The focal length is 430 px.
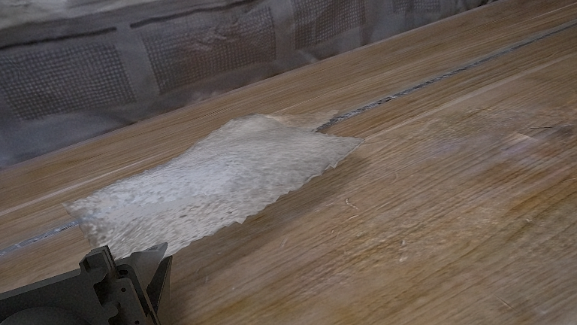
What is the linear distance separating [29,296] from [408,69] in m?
0.591

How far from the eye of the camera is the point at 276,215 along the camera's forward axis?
15.56 inches

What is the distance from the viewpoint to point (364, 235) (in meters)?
0.345

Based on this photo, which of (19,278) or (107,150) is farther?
(107,150)

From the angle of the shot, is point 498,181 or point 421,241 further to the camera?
point 498,181

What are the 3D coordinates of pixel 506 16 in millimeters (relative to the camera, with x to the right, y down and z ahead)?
(412, -277, 813)

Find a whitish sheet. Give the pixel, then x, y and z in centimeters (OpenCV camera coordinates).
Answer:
(183, 211), at (-8.9, 4.2, 36.7)

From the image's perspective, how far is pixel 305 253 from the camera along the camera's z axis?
13.43 inches

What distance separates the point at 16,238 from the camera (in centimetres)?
46.0

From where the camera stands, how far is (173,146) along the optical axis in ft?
1.947

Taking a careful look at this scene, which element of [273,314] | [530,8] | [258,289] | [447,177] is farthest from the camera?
[530,8]

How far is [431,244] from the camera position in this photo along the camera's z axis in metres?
0.320

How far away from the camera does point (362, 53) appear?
2.620 feet

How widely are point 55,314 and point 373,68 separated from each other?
60.1 cm

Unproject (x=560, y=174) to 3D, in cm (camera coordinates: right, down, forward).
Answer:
(22.8, 1.0, 36.1)

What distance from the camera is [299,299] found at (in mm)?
300

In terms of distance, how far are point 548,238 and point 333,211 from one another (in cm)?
16.5

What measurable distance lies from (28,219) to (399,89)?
49.5cm
